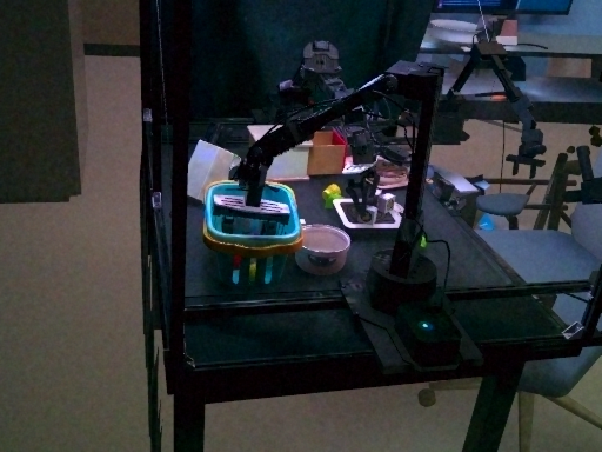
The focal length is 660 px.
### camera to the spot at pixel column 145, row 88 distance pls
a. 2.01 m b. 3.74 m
a

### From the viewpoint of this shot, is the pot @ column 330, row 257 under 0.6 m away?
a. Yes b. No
b

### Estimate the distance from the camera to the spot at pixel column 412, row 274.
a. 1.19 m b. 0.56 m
a

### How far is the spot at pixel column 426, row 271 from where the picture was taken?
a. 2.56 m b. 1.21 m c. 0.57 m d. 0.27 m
b

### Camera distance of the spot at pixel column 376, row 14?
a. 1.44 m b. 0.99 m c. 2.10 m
c

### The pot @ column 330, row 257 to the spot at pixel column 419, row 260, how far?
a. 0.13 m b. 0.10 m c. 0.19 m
c

